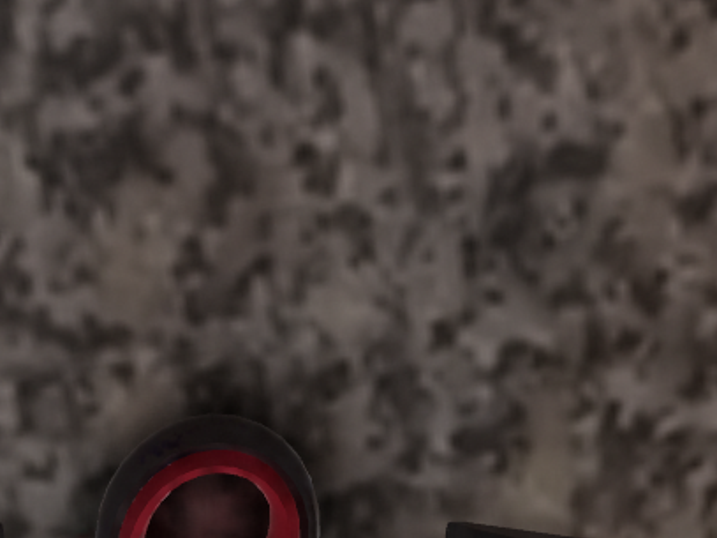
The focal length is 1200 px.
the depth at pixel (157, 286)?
~0.166m
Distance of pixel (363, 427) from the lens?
~0.173m
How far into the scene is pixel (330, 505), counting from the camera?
~0.175m
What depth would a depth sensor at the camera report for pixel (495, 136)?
~0.167m
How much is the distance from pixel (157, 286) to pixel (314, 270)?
~0.022m
